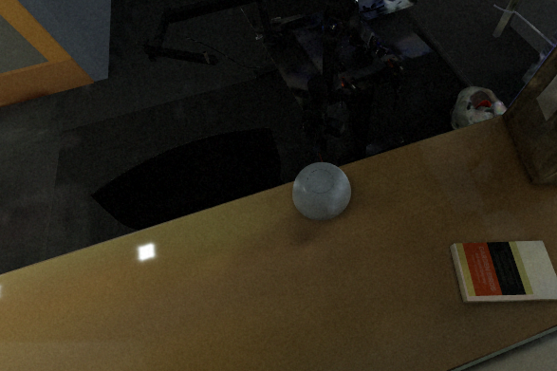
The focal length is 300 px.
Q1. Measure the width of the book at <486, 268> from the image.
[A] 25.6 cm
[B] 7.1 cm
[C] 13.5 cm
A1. [C]

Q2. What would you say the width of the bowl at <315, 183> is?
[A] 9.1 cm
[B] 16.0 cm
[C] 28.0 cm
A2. [B]

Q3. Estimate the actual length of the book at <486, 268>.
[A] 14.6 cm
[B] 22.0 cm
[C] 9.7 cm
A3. [B]

